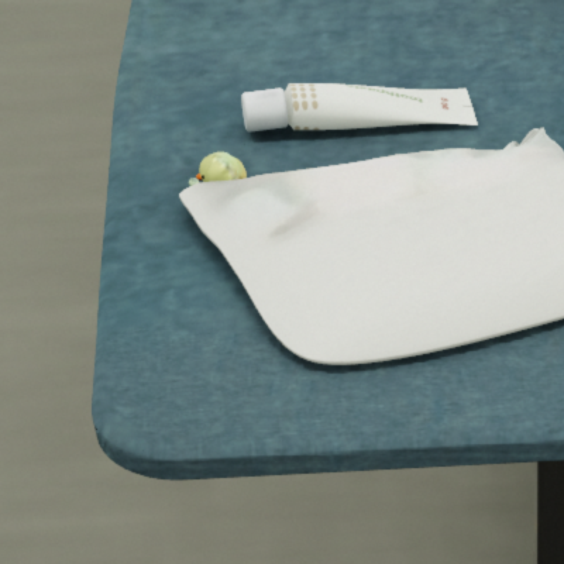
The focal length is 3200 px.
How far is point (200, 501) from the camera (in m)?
3.335
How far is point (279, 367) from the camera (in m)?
2.311
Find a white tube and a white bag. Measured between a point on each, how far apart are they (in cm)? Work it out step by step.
White tube: at (332, 106), depth ≈ 253.6 cm
White bag: at (443, 234), depth ≈ 238.5 cm
Difference across the image ≈ 13.6 cm
Depth difference = 253.6 - 238.5 = 15.1 cm
Straight-line distance = √(difference across the image² + depth difference²) = √(13.6² + 15.1²) = 20.3 cm
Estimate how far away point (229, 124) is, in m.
2.565
